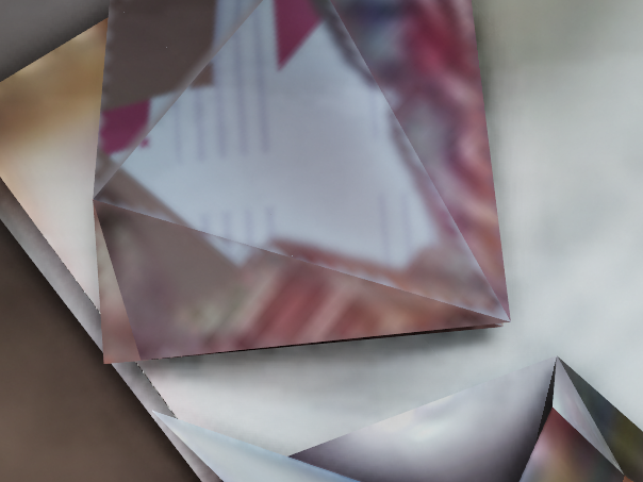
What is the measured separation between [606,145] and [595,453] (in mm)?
58

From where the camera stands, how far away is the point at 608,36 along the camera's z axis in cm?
21.1

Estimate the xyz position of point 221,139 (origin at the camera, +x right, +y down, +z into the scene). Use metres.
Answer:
(-0.018, -0.018, 0.204)

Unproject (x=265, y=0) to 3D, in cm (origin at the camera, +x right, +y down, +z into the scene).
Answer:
(-1.0, -4.5, 20.8)

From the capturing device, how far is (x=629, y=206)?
20.9 centimetres

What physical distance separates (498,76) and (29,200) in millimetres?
90

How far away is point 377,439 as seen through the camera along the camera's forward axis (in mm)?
205

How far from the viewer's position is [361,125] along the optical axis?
0.200 meters

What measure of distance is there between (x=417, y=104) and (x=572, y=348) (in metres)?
0.053

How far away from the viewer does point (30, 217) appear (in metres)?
0.207

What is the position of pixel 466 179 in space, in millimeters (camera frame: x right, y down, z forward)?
(25, -11, 196)

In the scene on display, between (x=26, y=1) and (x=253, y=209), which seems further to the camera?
(x=26, y=1)

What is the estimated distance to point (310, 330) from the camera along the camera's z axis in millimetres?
196

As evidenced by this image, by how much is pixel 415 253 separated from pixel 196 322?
41 mm

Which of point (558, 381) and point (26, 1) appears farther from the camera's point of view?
point (26, 1)

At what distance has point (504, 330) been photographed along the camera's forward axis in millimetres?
207

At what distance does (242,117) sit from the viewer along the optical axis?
0.669 ft

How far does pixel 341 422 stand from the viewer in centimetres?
20.6

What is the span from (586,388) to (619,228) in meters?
0.031

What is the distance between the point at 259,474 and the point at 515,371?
0.164ft
